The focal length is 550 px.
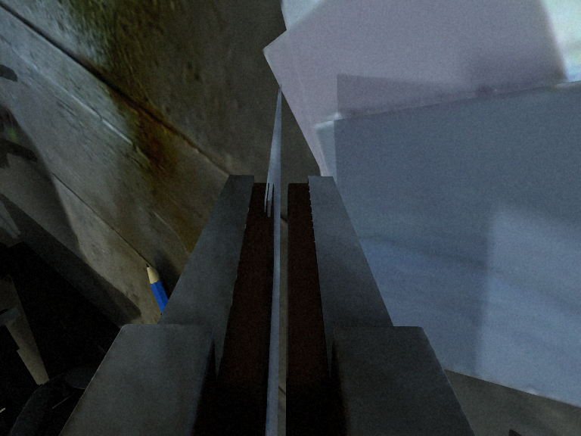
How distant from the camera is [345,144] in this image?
21.7 centimetres

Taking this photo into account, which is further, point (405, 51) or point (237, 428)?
point (405, 51)

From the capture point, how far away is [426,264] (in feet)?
0.707

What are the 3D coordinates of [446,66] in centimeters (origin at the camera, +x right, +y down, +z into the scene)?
(5.1, -4.9, 17.8)

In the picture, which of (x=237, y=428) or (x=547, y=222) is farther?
(x=547, y=222)

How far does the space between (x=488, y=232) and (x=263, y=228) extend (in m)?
0.143

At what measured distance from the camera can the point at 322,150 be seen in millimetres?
227

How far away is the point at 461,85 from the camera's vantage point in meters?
0.177

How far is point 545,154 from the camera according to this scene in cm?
16.4

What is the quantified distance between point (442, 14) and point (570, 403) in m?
0.143

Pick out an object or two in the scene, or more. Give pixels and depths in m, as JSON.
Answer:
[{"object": "blue pencil", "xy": [153, 279], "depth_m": 0.432}]

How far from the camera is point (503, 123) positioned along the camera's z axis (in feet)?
0.552

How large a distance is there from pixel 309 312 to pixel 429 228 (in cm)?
16.6

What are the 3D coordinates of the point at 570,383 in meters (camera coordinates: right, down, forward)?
(0.099, 0.058, 0.193)

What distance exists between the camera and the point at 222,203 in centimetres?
7.1

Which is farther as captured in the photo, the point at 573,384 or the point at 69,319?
the point at 69,319

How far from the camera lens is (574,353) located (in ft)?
0.614

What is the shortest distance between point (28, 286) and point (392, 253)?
0.549 m
